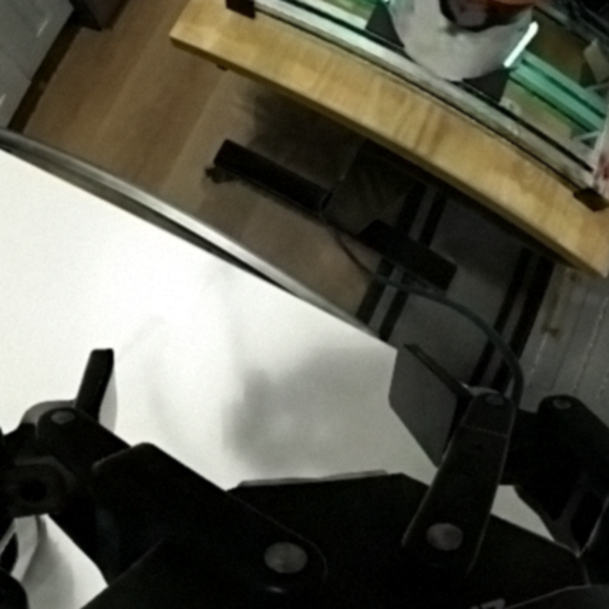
Input: Work out how far the teal cable seen at x=470, y=313 is from the camera's viewpoint.
[1] 2955 mm [2] 523 mm [3] 932 mm [4] 1659 mm
Output: 2
Input: Tell me how far into the scene the surface at x=537, y=234 sits, measured from the camera.
[1] 987 mm [2] 354 mm [3] 591 mm [4] 212 mm
Output: 3
Input: Tell me how far it is between the teal cable seen at x=470, y=313 and the surface at x=57, y=456.
[1] 484 mm [2] 324 mm
Output: 1
Input: Can you estimate how far the surface at x=2, y=484 is from the surface at x=184, y=411?
[1] 838 mm [2] 259 mm [3] 466 mm [4] 144 mm
Output: 2
